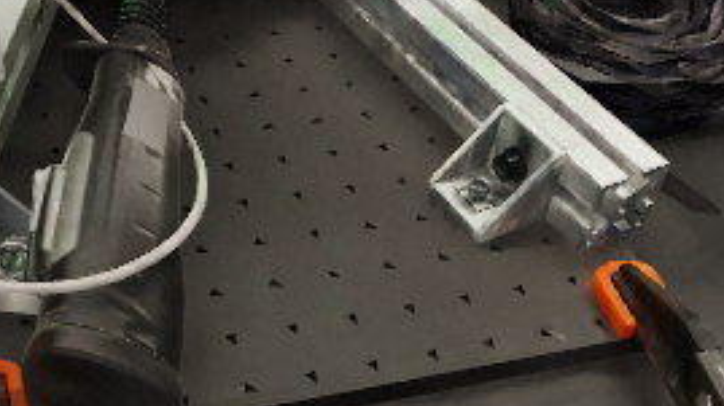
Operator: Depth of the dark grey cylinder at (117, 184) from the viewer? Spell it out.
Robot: Four hundred six millimetres.
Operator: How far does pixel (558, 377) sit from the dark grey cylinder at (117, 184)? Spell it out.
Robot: One hundred ninety-four millimetres.
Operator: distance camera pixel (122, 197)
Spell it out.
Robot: Four hundred three millimetres.
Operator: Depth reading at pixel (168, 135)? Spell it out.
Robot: Four hundred forty-five millimetres.
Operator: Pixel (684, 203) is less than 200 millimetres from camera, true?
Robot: No.
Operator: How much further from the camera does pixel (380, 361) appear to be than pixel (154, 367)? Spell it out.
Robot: Sixty-two millimetres.
